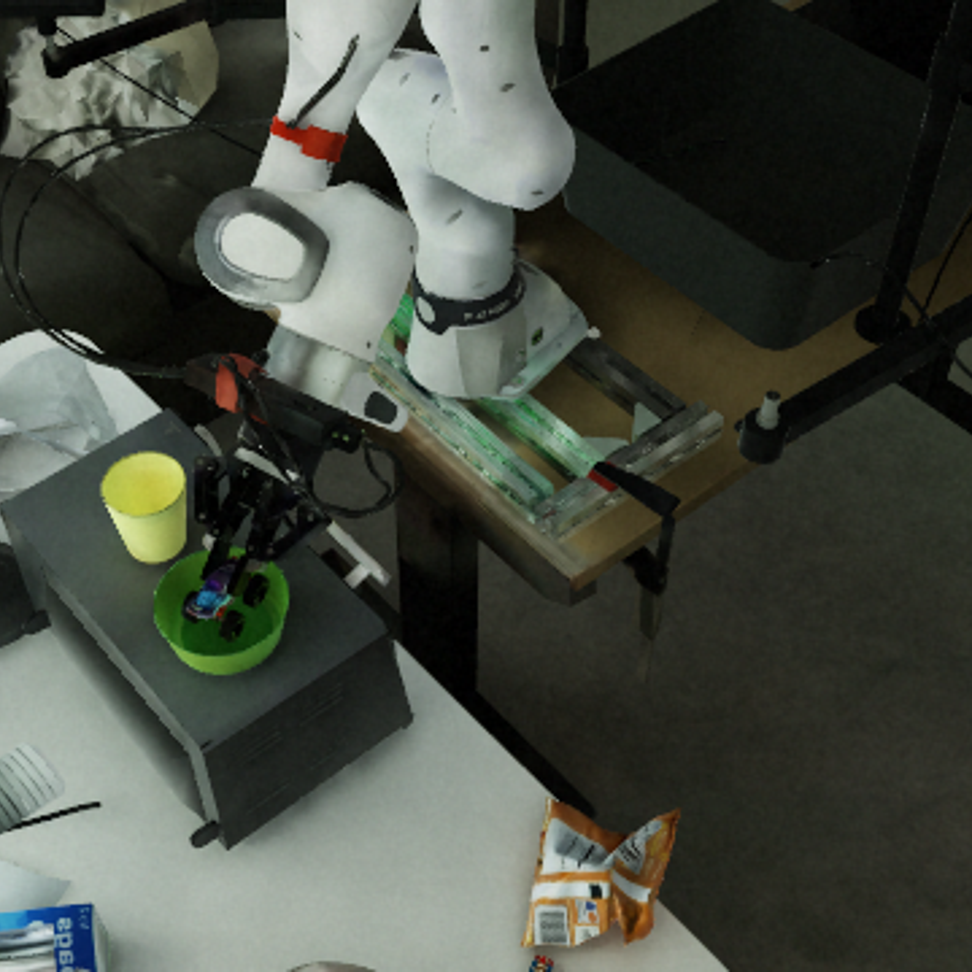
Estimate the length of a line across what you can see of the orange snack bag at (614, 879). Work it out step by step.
Physical size ≈ 10.6 cm
Opposite edges: (537, 866), (658, 887)
Size in pixels = √((658 − 537)² + (887 − 866)²) = 123 px
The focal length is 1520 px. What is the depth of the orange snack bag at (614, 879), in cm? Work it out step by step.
Distance = focal length × physical size / size in pixels = 1520 × 10.6 / 123 = 131.0 cm
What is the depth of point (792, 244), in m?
1.97
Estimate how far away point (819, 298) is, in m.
1.78
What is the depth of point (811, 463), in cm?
266.0
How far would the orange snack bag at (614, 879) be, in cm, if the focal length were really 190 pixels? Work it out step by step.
Distance = focal length × physical size / size in pixels = 190 × 10.6 / 123 = 16.4 cm
